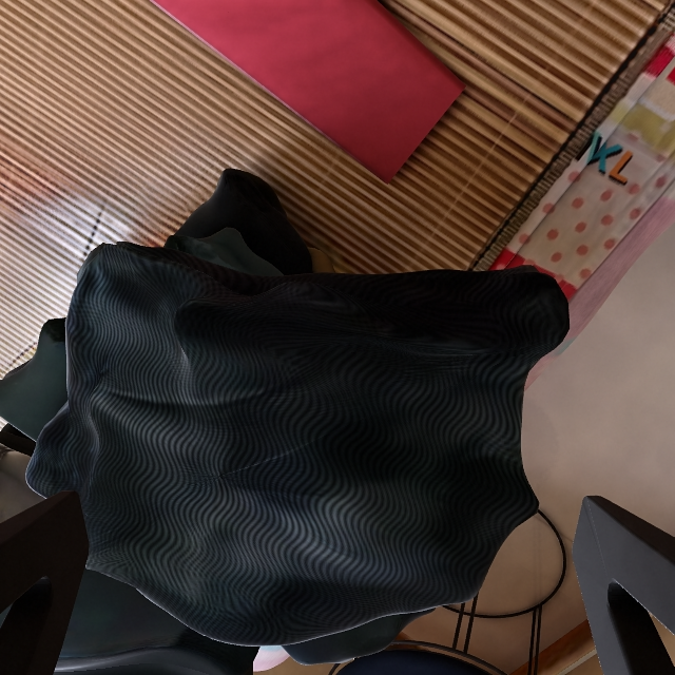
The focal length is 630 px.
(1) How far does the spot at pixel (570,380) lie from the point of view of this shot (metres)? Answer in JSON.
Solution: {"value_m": 1.042}
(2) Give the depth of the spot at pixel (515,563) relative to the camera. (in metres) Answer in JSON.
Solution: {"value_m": 1.238}
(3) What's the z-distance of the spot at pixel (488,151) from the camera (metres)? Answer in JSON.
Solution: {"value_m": 0.417}
